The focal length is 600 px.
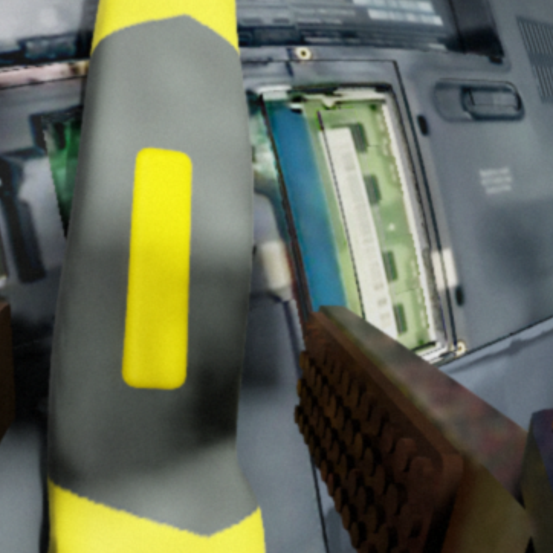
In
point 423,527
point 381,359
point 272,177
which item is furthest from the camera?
point 272,177

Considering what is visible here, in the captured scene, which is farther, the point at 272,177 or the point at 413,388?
the point at 272,177

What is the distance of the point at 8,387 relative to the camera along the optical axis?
88mm

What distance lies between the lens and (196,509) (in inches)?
3.77

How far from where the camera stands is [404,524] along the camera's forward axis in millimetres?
51

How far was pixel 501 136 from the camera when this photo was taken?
0.574 feet

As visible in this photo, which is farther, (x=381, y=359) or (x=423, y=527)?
(x=381, y=359)

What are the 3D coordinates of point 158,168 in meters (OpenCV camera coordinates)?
(-0.019, -0.018, 0.097)

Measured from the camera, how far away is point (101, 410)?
88 mm

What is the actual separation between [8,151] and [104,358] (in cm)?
4.6

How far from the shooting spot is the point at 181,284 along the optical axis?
0.10 metres

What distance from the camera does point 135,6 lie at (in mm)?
102

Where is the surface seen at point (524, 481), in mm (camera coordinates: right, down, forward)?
(18, 14, 39)

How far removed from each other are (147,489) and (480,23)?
178 millimetres

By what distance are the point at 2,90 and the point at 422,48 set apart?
134mm

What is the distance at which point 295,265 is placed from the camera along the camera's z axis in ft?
0.44

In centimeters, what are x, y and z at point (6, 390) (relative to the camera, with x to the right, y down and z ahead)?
(-4.3, 1.8, 8.7)

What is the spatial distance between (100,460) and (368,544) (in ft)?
0.15

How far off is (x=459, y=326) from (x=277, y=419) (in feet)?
0.20

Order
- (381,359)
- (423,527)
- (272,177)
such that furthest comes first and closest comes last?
(272,177) > (381,359) > (423,527)

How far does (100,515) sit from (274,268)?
0.216ft

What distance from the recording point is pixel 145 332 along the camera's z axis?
9.2 cm

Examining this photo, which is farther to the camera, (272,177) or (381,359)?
(272,177)
